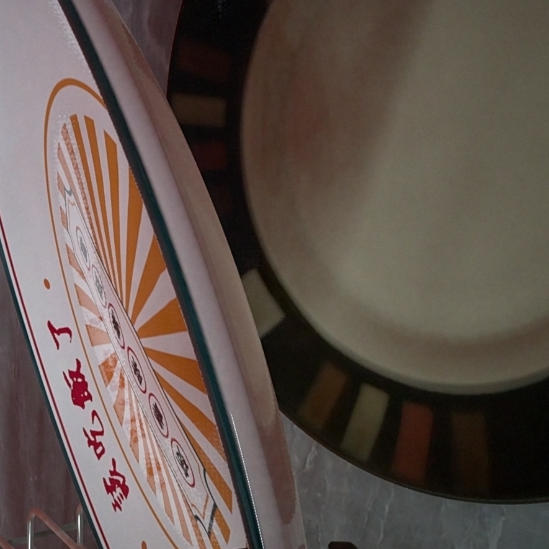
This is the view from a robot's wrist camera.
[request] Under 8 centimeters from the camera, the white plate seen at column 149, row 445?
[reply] No.
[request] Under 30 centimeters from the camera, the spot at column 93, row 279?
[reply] Yes.
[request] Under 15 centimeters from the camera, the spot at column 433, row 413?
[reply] No.
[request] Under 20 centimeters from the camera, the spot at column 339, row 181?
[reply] No.
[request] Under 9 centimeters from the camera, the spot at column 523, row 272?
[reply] No.
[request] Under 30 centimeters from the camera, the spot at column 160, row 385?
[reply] Yes.
